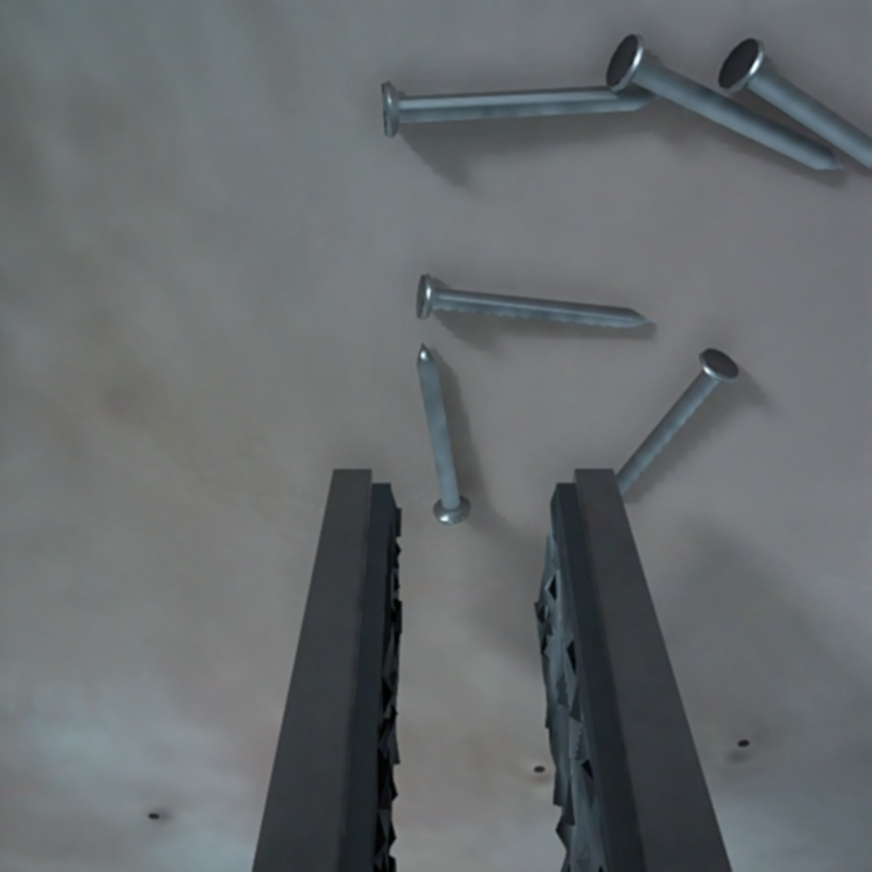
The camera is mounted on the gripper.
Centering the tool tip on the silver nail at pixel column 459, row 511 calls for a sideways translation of 0.1 cm left.
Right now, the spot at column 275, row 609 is 3.7 cm from the gripper tips.
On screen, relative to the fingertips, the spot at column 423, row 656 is lower.
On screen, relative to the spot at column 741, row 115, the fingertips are lower.
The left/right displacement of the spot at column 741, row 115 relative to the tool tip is 2.2 cm right.
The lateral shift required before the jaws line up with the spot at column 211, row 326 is 2.7 cm left.
